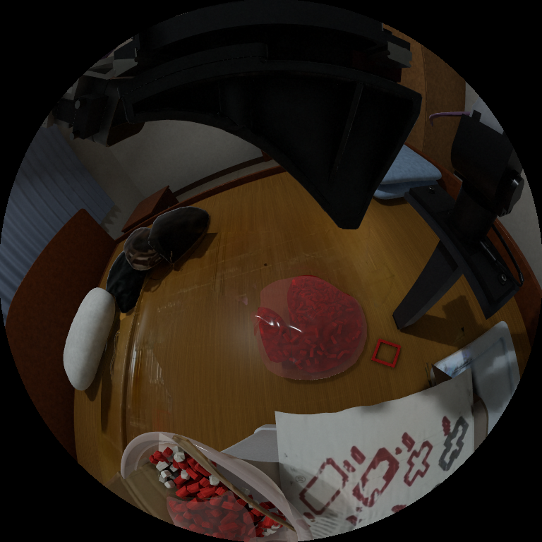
In camera coordinates, the white rounded cuboid at [79, 362] has a depth of 19.4 inches.
In camera coordinates, the surface at [402, 154] has a depth of 24.4 inches.
In camera coordinates, the surface at [83, 309] has a depth of 24.8 inches.
In camera coordinates, the surface at [89, 250] has a depth of 40.6 inches.
In camera coordinates, the surface at [93, 255] has a depth of 42.2 inches.
